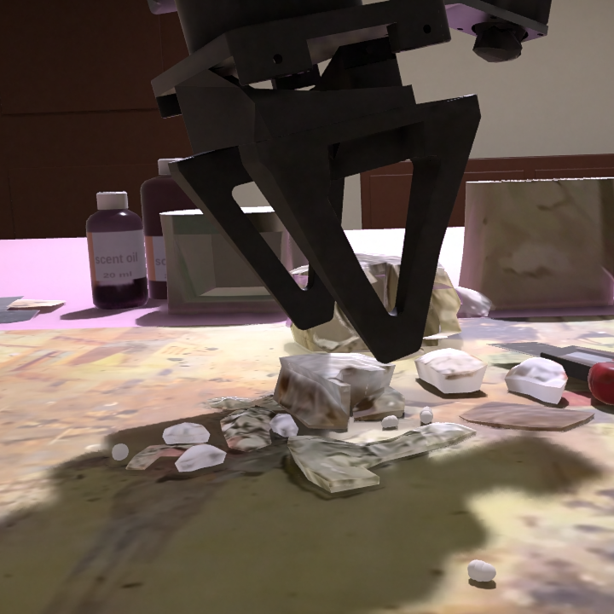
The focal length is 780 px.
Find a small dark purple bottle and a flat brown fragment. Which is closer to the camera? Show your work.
Small dark purple bottle: at (114, 241), depth ~ 49.5 cm
Flat brown fragment: at (500, 416), depth ~ 24.9 cm
Compare the depths: 24.9 < 49.5
Answer: flat brown fragment
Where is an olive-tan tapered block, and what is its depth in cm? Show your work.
Location: (512, 255)
Edges: (539, 179), (543, 308)
Apparent size = sqrt((543 - 539)**2 + (308 - 179)**2) = 129 px
Physical size ~ 7.5 cm
Depth = focal length * physical size / apparent size = 780 * 7.5 / 129 = 45.3 cm
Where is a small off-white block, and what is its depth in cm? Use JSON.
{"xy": [456, 362], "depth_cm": 28.7}
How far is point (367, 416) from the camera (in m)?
0.254
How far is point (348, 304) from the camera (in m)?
0.225
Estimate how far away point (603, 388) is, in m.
0.258
